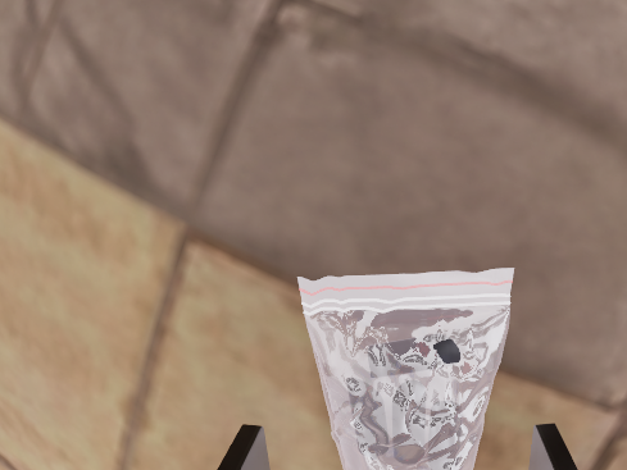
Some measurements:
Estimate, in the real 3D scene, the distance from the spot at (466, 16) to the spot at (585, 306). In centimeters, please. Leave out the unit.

12.1

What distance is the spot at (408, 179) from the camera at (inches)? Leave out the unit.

7.1

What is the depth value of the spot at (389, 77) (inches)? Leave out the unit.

6.9

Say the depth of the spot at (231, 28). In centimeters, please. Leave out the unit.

18.3

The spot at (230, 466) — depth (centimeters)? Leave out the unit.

13.3

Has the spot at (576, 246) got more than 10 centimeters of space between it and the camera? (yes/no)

Yes.

